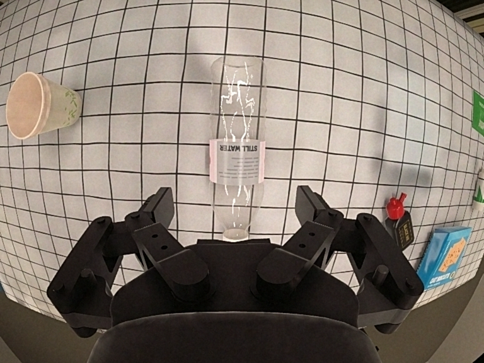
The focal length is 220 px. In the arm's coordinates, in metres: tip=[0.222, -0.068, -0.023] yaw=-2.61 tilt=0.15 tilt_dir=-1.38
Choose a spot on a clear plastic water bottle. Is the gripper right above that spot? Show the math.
Clear plastic water bottle: pixel (237, 74)
Going straight down, the gripper lands at: (231, 177)
Gap right in the image: about 0.007 m
Gap up in the image: about 0.098 m
Image right, in the arm's axes = (cos(yaw), sin(yaw)) = (cos(-2.61), sin(-2.61)) = (-0.862, -0.507)
Image up, in the arm's axes = (-sin(yaw), cos(yaw)) = (0.507, -0.862)
Move = gap right * image right + gap up * image up = 0.007 * (-0.862, -0.507) + 0.098 * (0.507, -0.862) = (0.044, -0.088) m
Target = tip + move = (0.222, -0.068) + (0.044, -0.088) = (0.266, -0.156) m
Length of the move = sqrt(0.044^2 + (-0.088)^2) = 0.098 m
Lined up (within 0.02 m)? 0.098 >= 0.02, so no
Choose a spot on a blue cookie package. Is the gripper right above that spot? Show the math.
Blue cookie package: pixel (441, 257)
Going straight down, the gripper lands at: (231, 177)
Gap right in the image: about 0.404 m
Gap up in the image: about -0.174 m
Image right, in the arm's axes = (cos(yaw), sin(yaw)) = (cos(-2.61), sin(-2.61)) = (-0.862, -0.507)
Image up, in the arm's axes = (-sin(yaw), cos(yaw)) = (0.507, -0.862)
Move = gap right * image right + gap up * image up = 0.404 * (-0.862, -0.507) + (-0.174) * (0.507, -0.862) = (-0.436, -0.055) m
Target = tip + move = (0.222, -0.068) + (-0.436, -0.055) = (-0.214, -0.123) m
Length of the move = sqrt((-0.436)^2 + (-0.055)^2) = 0.439 m
Lined up (within 0.02 m)? 0.439 >= 0.02, so no
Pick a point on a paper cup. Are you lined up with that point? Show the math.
Paper cup: pixel (28, 94)
Going straight down, the gripper lands at: (231, 177)
Gap right in the image: about -0.251 m
Gap up in the image: about 0.113 m
Image right, in the arm's axes = (cos(yaw), sin(yaw)) = (cos(-2.61), sin(-2.61)) = (-0.862, -0.507)
Image up, in the arm's axes = (-sin(yaw), cos(yaw)) = (0.507, -0.862)
Move = gap right * image right + gap up * image up = -0.251 * (-0.862, -0.507) + 0.113 * (0.507, -0.862) = (0.274, 0.030) m
Target = tip + move = (0.222, -0.068) + (0.274, 0.030) = (0.496, -0.038) m
Length of the move = sqrt(0.274^2 + 0.030^2) = 0.276 m
Lined up (within 0.02 m)? 0.276 >= 0.02, so no
